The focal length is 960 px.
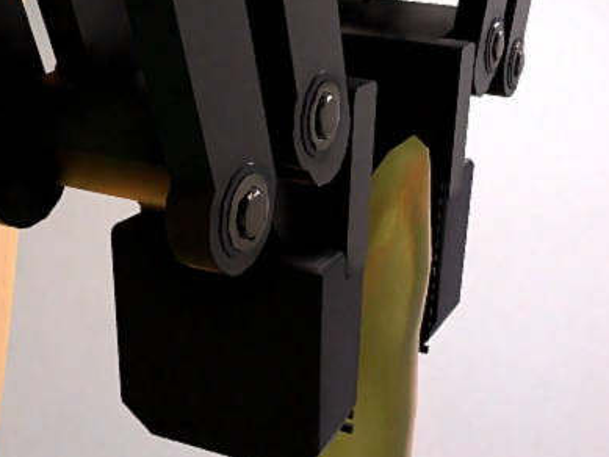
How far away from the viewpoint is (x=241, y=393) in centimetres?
7.4

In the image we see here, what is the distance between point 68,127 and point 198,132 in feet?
0.038

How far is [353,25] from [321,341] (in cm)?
3.6

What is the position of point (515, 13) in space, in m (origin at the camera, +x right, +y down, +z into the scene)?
(0.022, -0.022, 0.098)

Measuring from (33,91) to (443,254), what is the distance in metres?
0.045

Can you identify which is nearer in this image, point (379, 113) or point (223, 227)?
point (223, 227)

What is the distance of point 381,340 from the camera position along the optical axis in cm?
8.5

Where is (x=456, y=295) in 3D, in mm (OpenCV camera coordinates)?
(16, 7, 98)

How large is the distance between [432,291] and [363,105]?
2.9 cm

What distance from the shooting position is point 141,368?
0.254 feet

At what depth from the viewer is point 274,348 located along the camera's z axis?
0.071 meters

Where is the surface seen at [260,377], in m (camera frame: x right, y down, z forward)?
(-0.003, 0.011, 0.072)

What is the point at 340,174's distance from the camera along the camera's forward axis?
0.069 meters

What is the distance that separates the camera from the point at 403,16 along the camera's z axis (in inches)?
3.76

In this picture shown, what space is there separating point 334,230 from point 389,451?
3.0 cm

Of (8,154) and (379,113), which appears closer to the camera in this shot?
(8,154)

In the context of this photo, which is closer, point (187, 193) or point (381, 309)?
point (187, 193)

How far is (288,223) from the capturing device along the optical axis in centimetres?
6.8

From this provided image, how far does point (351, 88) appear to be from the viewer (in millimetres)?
67

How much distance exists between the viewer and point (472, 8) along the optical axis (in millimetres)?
89
